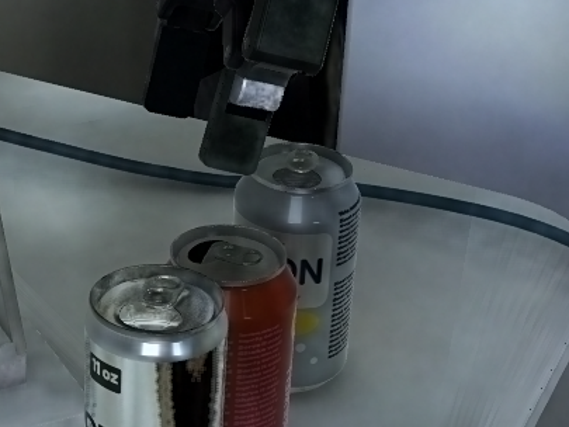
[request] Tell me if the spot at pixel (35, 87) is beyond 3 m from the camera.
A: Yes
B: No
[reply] B
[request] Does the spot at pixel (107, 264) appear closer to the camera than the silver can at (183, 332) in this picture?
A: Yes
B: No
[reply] B
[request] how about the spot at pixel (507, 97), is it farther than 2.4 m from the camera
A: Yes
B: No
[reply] B
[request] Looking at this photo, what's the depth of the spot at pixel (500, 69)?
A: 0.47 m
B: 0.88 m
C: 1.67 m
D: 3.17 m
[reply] C
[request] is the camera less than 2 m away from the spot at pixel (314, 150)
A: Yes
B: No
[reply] A
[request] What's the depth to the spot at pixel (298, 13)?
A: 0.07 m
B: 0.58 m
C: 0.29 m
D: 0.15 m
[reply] B
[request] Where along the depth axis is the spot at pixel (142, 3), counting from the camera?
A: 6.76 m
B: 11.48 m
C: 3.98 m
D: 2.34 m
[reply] D
